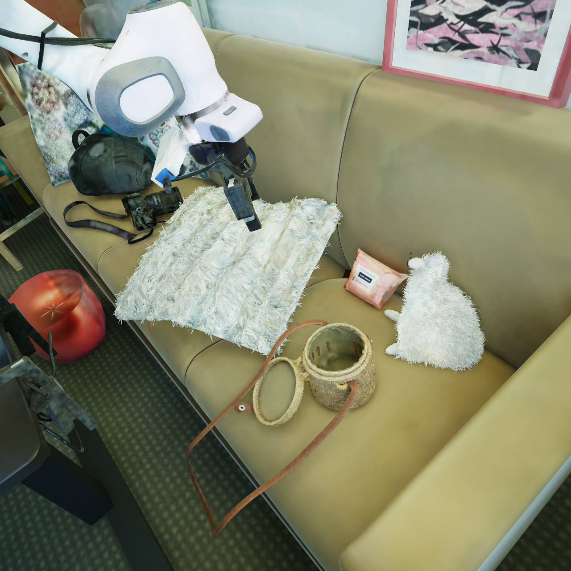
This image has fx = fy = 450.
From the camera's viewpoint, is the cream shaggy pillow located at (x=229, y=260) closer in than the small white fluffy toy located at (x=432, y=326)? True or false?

False.

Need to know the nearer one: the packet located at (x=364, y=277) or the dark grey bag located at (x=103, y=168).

The packet.

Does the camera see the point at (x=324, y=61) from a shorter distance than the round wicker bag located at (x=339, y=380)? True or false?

False.

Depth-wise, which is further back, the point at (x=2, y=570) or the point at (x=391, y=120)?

The point at (x=2, y=570).

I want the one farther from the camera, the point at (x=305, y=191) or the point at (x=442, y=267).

The point at (x=305, y=191).

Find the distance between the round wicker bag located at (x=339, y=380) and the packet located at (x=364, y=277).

0.338 m.

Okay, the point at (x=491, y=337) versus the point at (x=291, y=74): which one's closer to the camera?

The point at (x=491, y=337).

